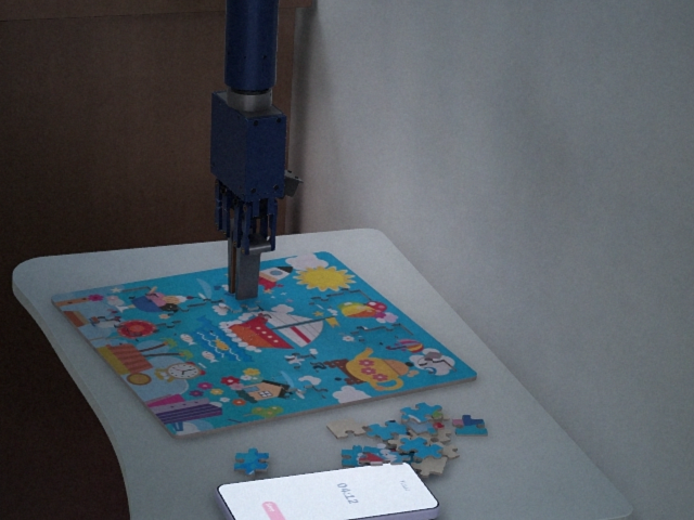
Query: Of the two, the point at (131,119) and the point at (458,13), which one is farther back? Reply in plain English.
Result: The point at (131,119) is farther.
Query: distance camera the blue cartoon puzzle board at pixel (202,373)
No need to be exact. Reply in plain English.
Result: The depth is 1.8 meters.
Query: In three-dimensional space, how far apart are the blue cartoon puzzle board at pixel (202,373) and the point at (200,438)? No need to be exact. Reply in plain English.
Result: The distance is about 0.1 meters.
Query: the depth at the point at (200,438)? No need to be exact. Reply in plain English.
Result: I'd say 1.7 meters.
